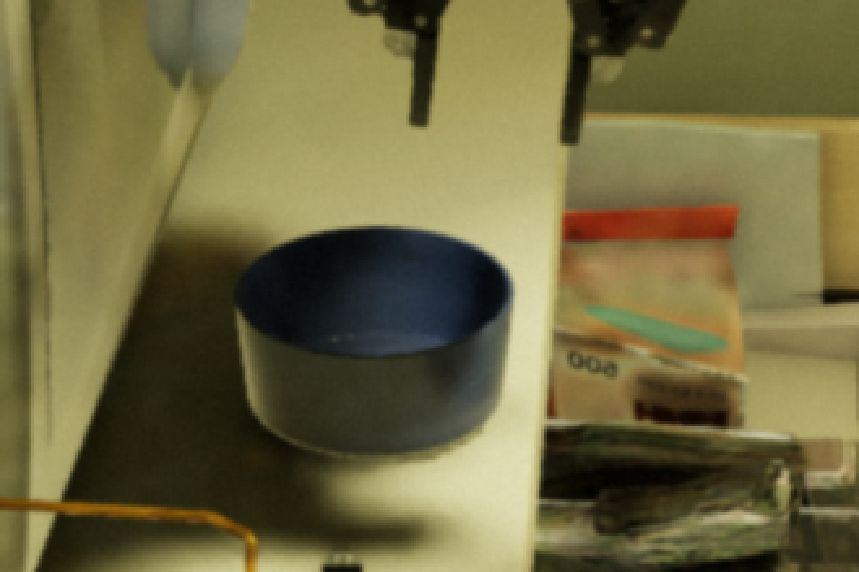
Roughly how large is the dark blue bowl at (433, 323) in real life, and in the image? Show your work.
True size ≈ 10.3 cm
Edge pixels: (239, 341), (509, 341)
Size in the image = 509 - 239 = 270 px
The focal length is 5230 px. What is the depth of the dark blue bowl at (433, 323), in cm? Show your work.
Distance from the camera = focal length · true size / size in the image = 5230 · 10.3 / 270 = 199.5 cm
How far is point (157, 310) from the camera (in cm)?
210.6
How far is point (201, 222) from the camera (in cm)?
217.6
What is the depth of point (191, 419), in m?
2.027
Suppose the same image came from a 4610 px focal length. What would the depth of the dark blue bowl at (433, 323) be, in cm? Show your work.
Distance from the camera = focal length · true size / size in the image = 4610 · 10.3 / 270 = 175.9 cm
